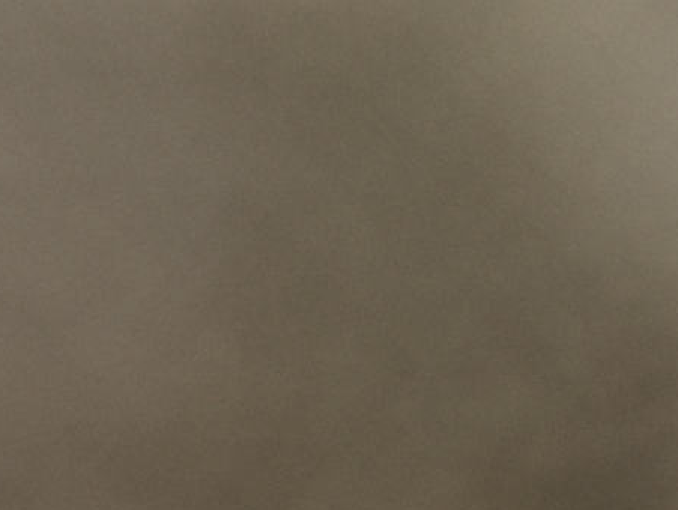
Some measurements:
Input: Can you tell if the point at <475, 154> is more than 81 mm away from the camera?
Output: Yes
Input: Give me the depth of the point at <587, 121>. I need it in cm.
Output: Around 10.2 cm
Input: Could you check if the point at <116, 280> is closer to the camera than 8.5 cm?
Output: No
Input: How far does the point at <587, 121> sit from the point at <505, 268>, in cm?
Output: Around 1.9 cm
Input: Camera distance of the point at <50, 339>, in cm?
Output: Around 11.1 cm
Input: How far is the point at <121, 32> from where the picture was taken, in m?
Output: Around 0.106 m
